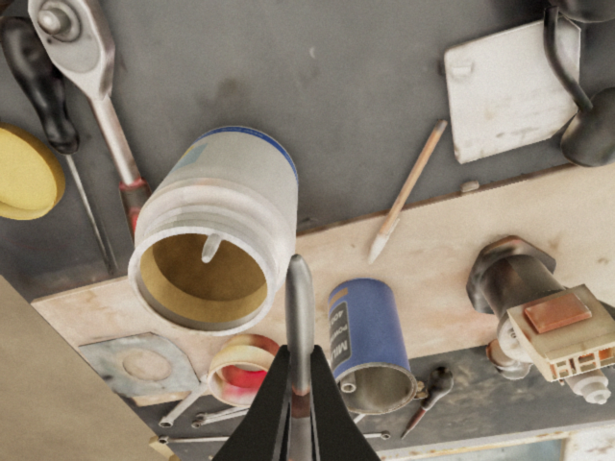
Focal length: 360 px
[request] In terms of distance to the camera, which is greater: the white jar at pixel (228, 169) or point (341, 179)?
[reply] Point (341, 179).
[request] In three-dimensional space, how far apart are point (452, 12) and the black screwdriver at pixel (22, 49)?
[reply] About 307 millimetres.
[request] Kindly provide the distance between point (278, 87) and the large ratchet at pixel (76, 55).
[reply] About 148 millimetres.
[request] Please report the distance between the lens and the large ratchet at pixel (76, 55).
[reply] About 259 millimetres.
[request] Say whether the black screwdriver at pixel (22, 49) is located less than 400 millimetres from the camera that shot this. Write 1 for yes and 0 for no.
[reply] 1
